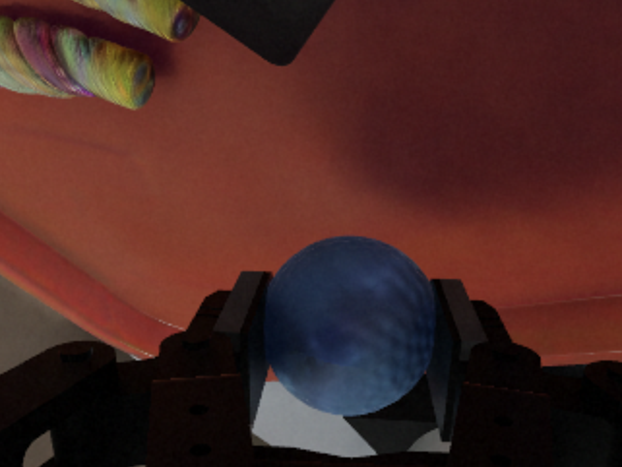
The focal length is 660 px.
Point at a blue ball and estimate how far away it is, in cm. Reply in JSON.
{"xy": [361, 328], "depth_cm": 13.2}
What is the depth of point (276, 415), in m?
0.416
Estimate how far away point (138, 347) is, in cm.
31.3
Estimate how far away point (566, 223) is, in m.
0.189
